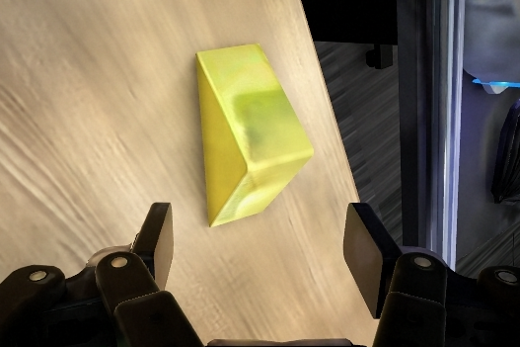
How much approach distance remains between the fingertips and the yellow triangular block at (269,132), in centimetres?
Around 6.5 cm.

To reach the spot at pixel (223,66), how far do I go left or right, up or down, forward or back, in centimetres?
1.4 cm left, 4.4 cm up, 8.9 cm forward.

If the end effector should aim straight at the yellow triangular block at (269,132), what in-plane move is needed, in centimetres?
0.9 cm right, 1.5 cm up.

